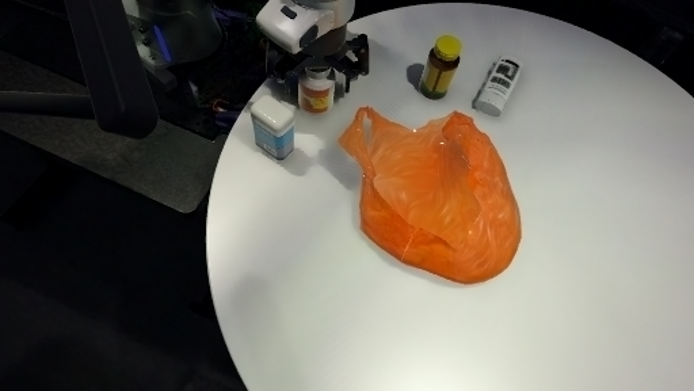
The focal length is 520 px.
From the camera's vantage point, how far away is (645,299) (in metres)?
0.75

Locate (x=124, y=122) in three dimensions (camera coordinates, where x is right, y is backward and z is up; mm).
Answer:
(-151, -354, 49)

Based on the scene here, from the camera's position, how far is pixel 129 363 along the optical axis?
1594mm

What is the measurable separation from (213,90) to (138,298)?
0.99 metres

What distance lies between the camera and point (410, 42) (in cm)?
94.3

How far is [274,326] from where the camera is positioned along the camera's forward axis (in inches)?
26.95

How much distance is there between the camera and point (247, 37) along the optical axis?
3.461 ft

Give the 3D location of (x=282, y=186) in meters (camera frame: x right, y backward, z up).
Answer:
(-0.097, -0.783, 0.013)

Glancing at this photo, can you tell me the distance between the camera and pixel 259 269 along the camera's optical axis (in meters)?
0.72

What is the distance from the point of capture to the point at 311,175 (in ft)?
2.61

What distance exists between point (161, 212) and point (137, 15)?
1.06 metres

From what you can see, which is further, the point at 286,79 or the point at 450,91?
the point at 450,91

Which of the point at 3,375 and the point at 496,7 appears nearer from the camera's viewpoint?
the point at 496,7

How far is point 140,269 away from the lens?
174.1cm

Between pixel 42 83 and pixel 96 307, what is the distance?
0.94 m

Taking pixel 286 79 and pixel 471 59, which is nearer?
pixel 286 79

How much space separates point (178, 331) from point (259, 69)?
1000 mm

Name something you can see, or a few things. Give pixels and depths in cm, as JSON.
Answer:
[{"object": "orange plastic bag", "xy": [475, 212], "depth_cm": 79.0}, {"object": "yellow-lidded bottle", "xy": [431, 86], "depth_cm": 85.4}, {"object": "white bottle", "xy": [309, 95], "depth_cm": 80.3}]
